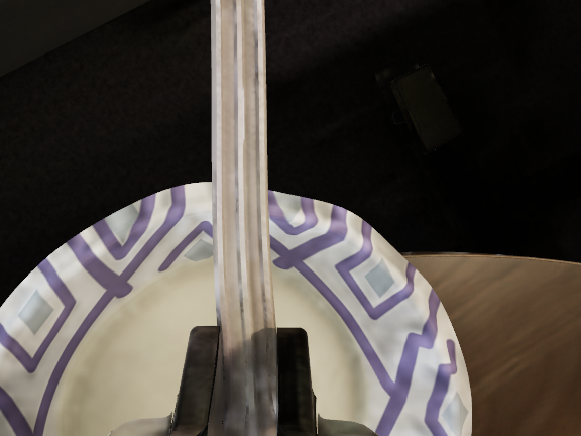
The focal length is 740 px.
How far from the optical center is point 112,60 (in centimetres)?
128.6

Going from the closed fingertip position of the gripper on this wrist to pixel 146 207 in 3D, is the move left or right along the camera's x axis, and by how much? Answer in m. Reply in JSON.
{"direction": "left", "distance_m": 0.032}

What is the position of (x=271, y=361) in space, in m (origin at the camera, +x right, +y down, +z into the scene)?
(-0.004, 0.032, 0.165)

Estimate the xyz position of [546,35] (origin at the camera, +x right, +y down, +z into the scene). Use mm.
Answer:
(499, -355, 1452)

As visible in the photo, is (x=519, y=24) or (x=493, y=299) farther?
(x=519, y=24)

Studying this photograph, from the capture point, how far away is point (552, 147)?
1.452 metres

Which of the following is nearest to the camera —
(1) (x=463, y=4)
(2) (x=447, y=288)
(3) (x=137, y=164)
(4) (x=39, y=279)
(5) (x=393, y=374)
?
(4) (x=39, y=279)

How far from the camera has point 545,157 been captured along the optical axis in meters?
1.448

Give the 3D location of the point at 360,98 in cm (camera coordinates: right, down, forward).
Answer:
(13.0, -22.2, 137.5)

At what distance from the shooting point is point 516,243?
4.327 feet

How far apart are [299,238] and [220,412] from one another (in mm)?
82

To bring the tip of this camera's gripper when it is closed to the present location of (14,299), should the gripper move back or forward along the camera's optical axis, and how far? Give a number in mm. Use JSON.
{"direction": "forward", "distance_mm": 39}

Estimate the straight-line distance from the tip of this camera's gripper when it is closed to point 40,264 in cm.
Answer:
7.5

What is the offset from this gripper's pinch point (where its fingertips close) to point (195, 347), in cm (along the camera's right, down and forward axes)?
(-1.0, -0.5, -1.3)

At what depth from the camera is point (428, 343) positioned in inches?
8.90

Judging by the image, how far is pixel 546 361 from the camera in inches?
10.71

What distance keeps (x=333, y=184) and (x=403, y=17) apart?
34.3 cm

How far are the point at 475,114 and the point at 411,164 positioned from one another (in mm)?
155

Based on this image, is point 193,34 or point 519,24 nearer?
point 193,34

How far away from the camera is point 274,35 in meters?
1.344

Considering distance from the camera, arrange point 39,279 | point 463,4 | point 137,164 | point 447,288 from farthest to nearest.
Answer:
point 463,4, point 137,164, point 447,288, point 39,279

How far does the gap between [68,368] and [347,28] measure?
4.002ft

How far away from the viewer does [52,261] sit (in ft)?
0.672

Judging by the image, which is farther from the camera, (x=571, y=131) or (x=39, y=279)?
(x=571, y=131)

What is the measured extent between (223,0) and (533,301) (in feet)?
0.603

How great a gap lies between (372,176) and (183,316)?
1.154 m

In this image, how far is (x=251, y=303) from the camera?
15.9cm
